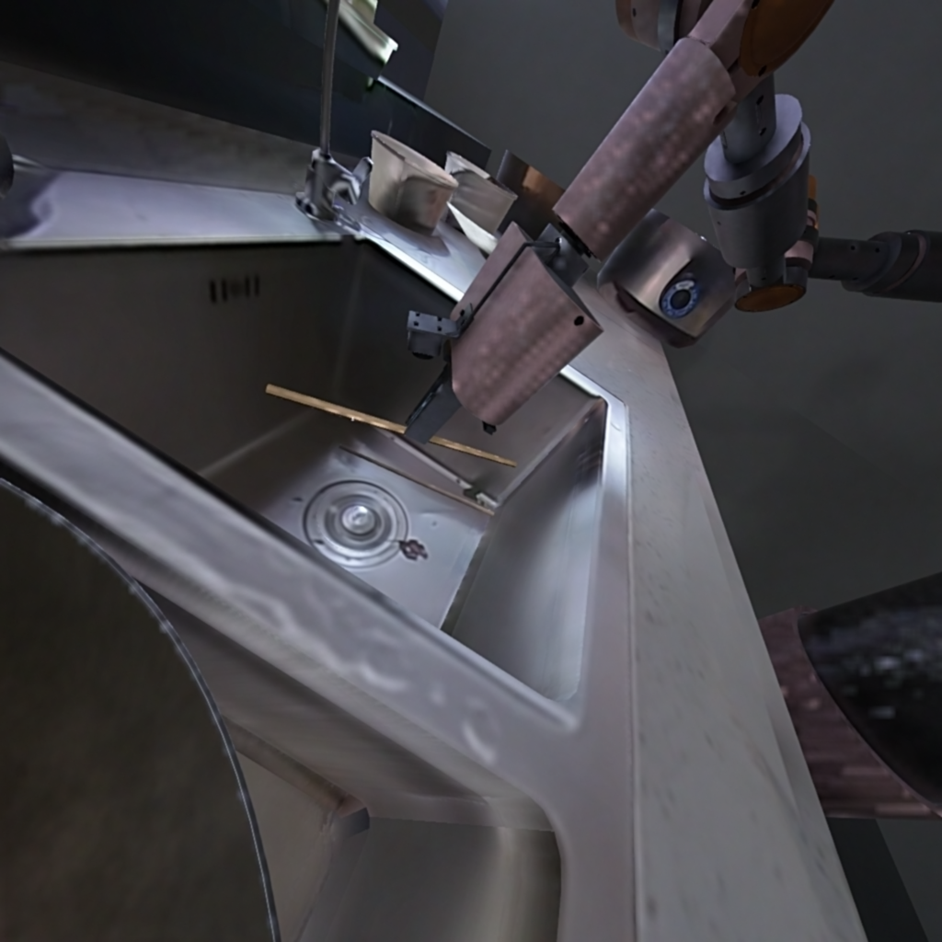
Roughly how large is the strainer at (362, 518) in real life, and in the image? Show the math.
True size ≈ 8.2 cm
Opposite edges: (317, 518), (395, 518)
Size in pixels = 395 − 317 = 78 px
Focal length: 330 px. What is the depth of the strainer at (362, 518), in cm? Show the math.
Distance = focal length × true size / size in pixels = 330 × 8.2 / 78 = 34.7 cm
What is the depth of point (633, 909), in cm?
9.5
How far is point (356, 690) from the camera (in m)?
0.102
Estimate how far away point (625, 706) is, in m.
0.135
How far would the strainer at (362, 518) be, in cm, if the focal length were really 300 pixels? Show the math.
Distance = focal length × true size / size in pixels = 300 × 8.2 / 78 = 31.5 cm
